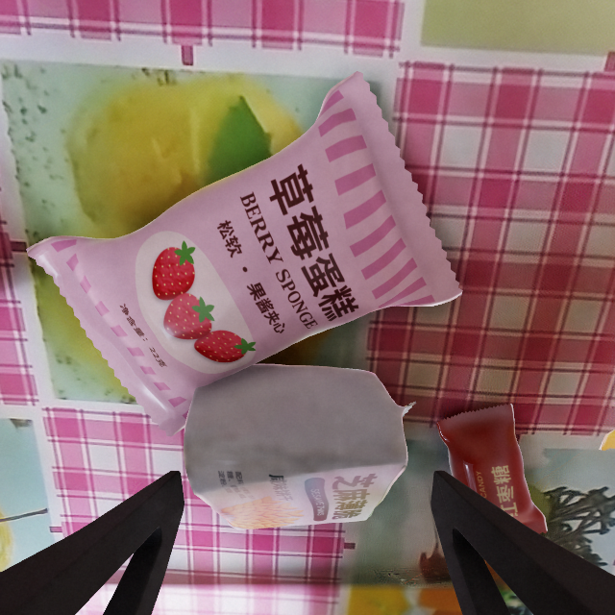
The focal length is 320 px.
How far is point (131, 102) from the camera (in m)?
0.100
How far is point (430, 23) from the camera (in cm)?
9.4
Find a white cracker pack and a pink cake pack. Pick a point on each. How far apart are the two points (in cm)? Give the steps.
White cracker pack: at (267, 431), depth ≈ 7.8 cm
Pink cake pack: at (221, 280), depth ≈ 7.4 cm
Gap across the image ≈ 3.8 cm
Depth gap = 7.8 − 7.4 = 0.4 cm
Total distance = √(gap across the image² + depth gap²) = √(3.8² + 0.4²) = 3.8 cm
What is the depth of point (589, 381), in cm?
12.3
